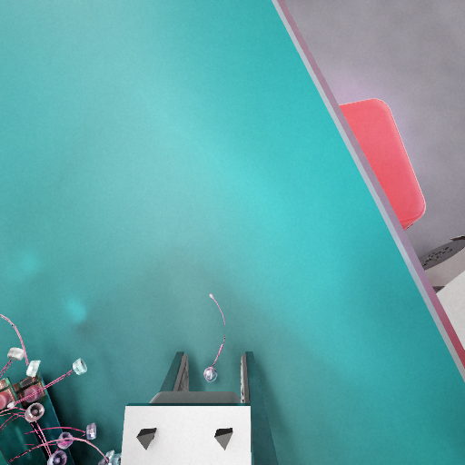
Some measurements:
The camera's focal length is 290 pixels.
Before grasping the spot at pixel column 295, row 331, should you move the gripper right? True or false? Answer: True
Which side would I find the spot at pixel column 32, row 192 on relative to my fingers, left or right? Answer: Easy: left.
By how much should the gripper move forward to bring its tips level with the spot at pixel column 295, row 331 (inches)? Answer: The spot at pixel column 295, row 331 is 0.7 inches ahead.
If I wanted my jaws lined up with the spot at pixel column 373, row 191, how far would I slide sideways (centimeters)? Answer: 10.4 centimeters right, roughly.
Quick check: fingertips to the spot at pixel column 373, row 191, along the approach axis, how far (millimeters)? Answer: About 50 millimeters along the axis.
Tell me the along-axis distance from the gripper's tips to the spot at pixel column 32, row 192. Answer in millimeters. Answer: 50 millimeters or so.
